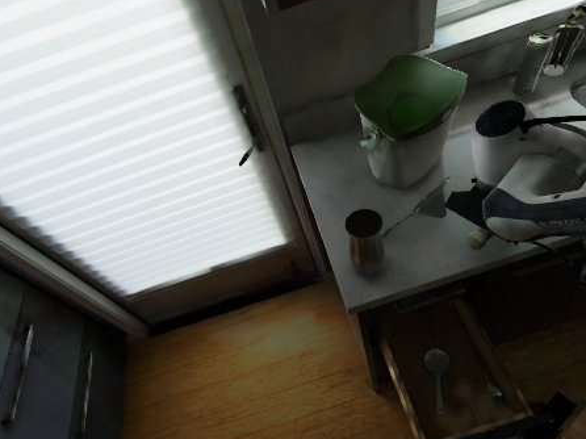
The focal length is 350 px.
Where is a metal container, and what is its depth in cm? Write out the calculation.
Position in the image: (368, 258)
Opposite edges: (349, 244), (383, 241)
Span in the image = √((383 - 349)² + (244 - 241)²) = 34 px
Actual span ≈ 7.2 cm
Distance from the camera = focal length × actual span / span in the image = 350 × 7.2 / 34 = 74.1 cm
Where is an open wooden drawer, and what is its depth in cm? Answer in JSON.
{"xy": [468, 392], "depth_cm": 94.1}
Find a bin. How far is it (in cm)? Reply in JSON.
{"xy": [400, 108], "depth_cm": 81.7}
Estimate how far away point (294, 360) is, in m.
1.710
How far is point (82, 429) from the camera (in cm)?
134.1
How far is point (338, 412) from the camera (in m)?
1.546
